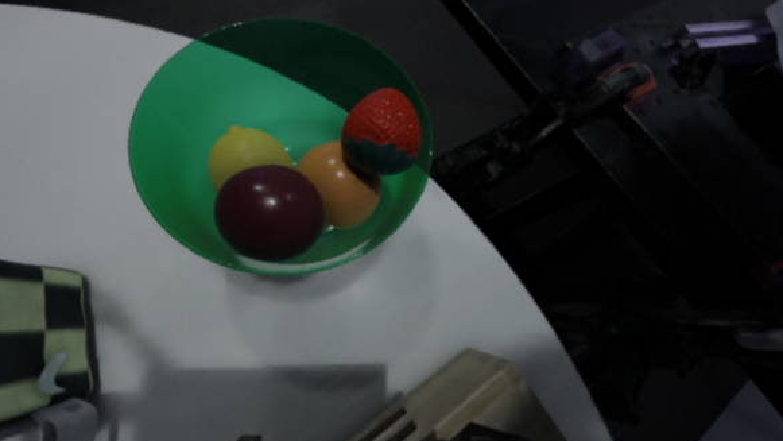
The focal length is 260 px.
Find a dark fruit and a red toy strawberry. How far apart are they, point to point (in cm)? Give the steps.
Dark fruit: at (285, 227), depth ~ 11.8 cm
Red toy strawberry: at (367, 140), depth ~ 13.0 cm
Difference in the image plane ~ 5.7 cm
Depth difference = 13.0 - 11.8 = 1.2 cm
Total distance = sqrt(difference in the image plane**2 + depth difference**2) = sqrt(5.7**2 + 1.2**2) = 5.8 cm
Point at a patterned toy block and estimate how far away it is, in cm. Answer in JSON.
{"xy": [12, 362], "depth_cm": 12.2}
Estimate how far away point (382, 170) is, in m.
0.143
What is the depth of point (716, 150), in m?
0.217
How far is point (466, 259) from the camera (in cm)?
21.3
